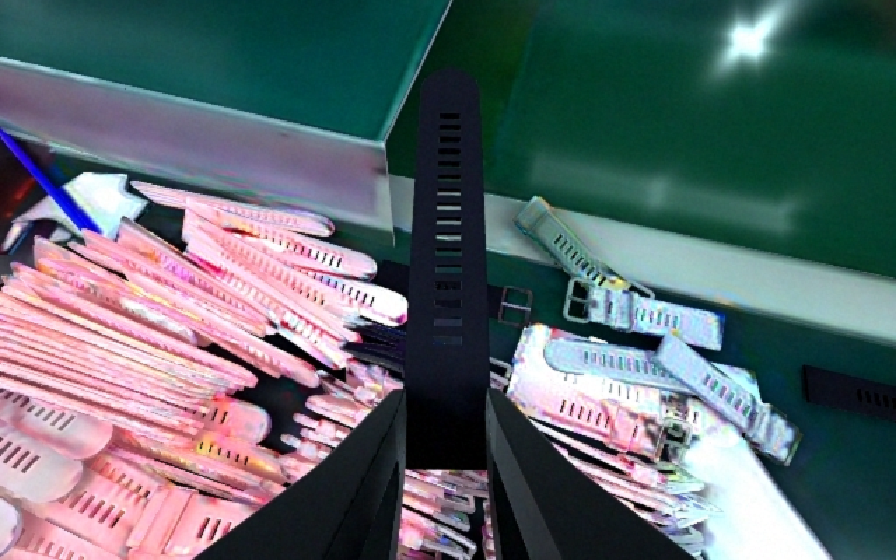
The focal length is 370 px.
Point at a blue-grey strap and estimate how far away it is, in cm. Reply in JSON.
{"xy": [555, 353], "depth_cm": 20.3}
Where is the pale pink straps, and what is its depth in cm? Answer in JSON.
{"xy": [534, 380], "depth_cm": 19.4}
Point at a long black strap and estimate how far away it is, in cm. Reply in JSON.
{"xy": [436, 433], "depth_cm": 8.5}
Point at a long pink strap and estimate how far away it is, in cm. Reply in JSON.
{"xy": [202, 255], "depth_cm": 21.3}
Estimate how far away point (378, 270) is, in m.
0.231
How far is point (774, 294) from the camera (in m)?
0.227
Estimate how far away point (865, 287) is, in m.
0.230
